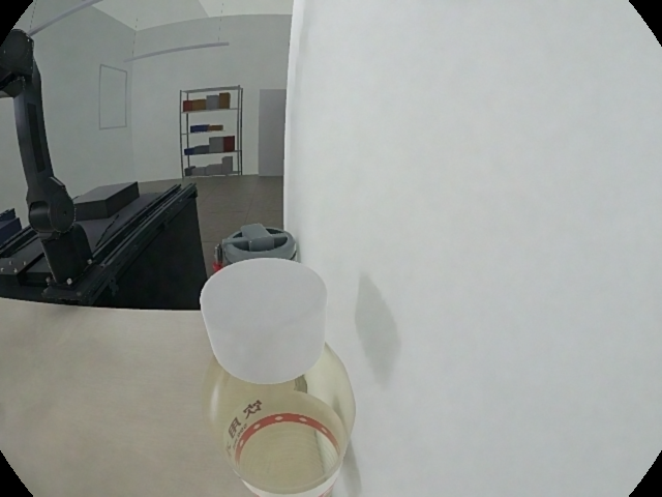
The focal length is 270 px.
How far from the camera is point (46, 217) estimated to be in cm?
24.9

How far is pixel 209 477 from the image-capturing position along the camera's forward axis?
157 mm

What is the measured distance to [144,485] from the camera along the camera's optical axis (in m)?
0.13

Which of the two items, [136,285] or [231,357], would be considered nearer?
[231,357]

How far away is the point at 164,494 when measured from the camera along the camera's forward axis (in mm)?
128

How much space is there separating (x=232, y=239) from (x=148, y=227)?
0.52 meters

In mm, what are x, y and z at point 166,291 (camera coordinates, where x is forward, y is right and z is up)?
(711, -511, -133)

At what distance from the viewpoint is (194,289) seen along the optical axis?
3.324ft

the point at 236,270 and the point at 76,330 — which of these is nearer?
the point at 236,270

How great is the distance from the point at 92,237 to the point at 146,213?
199mm

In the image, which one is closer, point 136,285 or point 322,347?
point 322,347

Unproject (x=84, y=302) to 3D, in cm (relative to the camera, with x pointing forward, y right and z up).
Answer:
(32.8, -44.4, -9.8)

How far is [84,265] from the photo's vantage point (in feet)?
1.14

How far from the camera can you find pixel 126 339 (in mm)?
286

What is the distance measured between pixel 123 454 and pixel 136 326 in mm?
205

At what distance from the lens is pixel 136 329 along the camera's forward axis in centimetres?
30.7

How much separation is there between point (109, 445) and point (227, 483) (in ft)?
0.44
